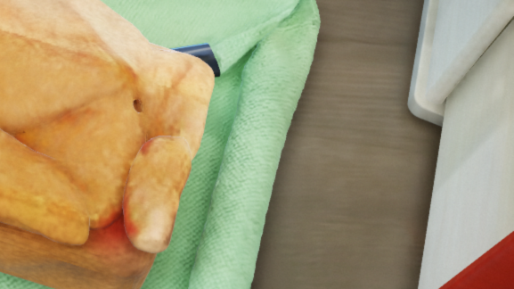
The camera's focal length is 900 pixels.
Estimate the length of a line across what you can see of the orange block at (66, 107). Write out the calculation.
True size ≈ 11.5 cm
Endpoints: (16, 277), (99, 0)
Size in the image = √((99 - 16)² + (277 - 0)²) = 289 px
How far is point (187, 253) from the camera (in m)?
0.381
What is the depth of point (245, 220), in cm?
37.0
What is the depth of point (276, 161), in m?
0.401
